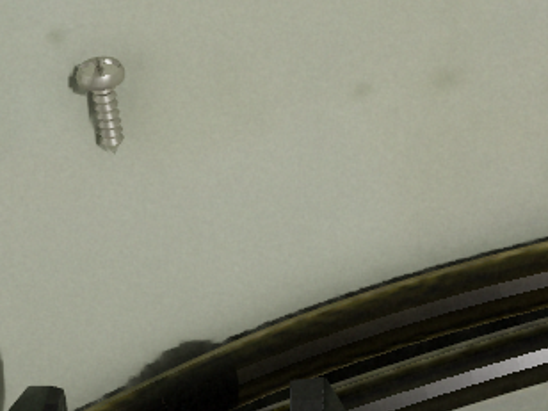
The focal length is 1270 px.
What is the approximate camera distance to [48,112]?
0.18 metres

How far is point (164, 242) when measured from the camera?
19.1 centimetres

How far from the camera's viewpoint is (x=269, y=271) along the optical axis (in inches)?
7.66

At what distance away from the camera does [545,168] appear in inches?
7.47

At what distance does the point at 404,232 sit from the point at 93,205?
0.05m

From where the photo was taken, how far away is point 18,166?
7.22 inches

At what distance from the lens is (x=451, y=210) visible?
192mm

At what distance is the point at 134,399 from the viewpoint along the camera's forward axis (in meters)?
0.20

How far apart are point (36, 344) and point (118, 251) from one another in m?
0.02

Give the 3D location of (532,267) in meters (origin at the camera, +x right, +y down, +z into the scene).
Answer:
(0.038, 0.009, 0.188)

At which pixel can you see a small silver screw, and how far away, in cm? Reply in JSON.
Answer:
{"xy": [100, 68], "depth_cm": 17.3}

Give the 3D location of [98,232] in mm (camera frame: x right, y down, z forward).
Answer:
(-26, 4, 189)

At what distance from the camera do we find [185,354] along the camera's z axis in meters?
0.20
